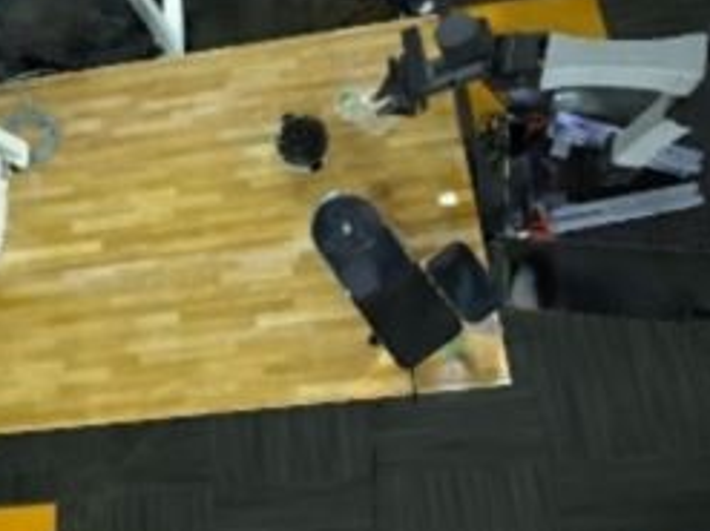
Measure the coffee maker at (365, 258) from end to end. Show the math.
True size: about 30.2 cm
Endpoints: (320, 198), (436, 352)
Size in pixels = sqrt((436 - 320)^2 + (352 - 198)^2) = 193 px
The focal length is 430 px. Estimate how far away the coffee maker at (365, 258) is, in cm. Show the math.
Distance = focal length * true size / size in pixels = 430 * 30.2 / 193 = 67.3 cm
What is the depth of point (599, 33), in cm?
183.9
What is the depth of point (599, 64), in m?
0.585
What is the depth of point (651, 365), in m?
1.548
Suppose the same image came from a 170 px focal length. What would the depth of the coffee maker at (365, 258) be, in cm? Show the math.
Distance = focal length * true size / size in pixels = 170 * 30.2 / 193 = 26.6 cm
